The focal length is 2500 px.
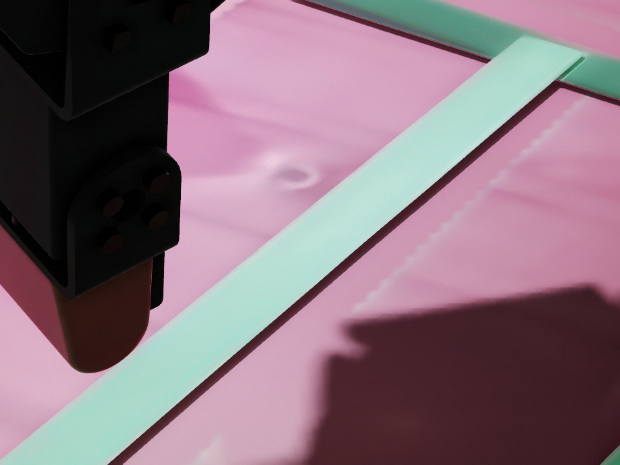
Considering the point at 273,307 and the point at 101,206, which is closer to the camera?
the point at 101,206

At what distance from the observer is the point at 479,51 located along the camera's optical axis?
569mm

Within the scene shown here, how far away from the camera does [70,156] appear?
0.361 metres

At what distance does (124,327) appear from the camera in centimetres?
40.3

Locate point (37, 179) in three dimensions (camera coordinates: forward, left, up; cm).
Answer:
(36.8, 4.0, 0.8)

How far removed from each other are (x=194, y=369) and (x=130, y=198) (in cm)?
9.3

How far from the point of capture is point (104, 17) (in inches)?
13.15

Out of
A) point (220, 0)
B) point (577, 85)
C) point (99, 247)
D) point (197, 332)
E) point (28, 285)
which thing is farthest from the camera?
point (577, 85)

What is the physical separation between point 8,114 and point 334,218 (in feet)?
0.493

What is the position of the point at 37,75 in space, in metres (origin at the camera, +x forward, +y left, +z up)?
(0.350, 0.038, 0.022)

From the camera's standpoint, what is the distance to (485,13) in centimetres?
58.5

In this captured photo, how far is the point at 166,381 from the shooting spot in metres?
0.459

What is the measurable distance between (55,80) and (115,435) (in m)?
0.111

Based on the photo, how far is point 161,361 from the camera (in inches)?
18.27

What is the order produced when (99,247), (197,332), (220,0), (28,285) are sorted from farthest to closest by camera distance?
(197,332), (28,285), (99,247), (220,0)

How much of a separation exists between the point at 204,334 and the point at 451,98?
0.105 m

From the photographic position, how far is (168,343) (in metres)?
0.469

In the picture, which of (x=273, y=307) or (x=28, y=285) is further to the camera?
(x=273, y=307)

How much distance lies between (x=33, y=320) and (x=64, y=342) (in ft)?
0.037

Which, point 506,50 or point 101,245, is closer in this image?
point 101,245

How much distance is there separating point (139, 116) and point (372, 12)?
0.226 m

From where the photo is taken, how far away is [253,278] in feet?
1.601

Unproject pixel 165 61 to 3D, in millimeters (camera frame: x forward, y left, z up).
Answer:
(349, 20, 24)
